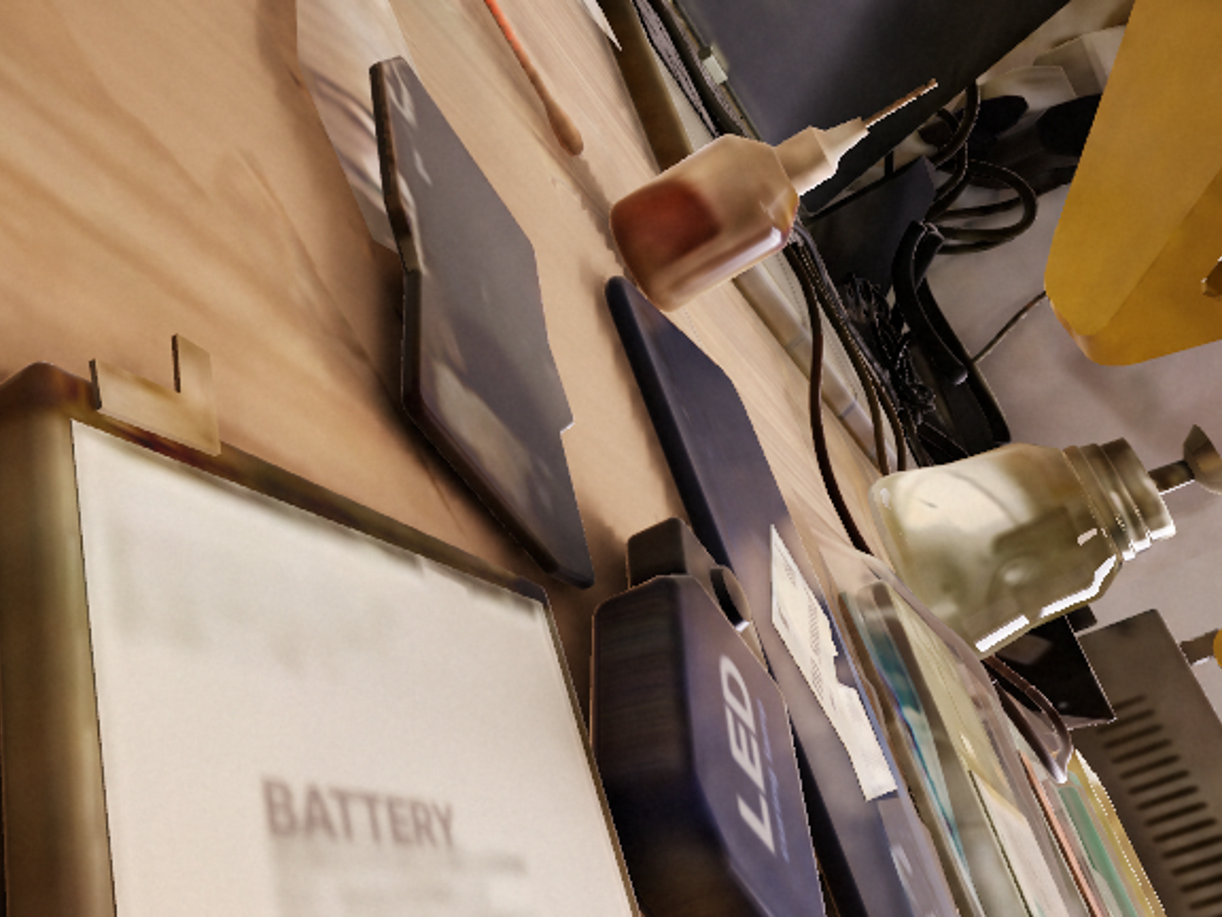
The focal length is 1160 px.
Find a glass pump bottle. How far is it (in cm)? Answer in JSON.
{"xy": [974, 567], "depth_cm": 38.1}
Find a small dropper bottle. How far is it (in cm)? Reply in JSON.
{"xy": [690, 204], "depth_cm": 23.2}
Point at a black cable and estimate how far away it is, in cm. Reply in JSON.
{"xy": [824, 302], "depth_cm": 45.5}
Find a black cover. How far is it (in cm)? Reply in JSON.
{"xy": [508, 385], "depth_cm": 13.4}
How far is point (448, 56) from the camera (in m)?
0.195
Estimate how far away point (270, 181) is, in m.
0.114
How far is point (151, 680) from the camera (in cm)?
6.1
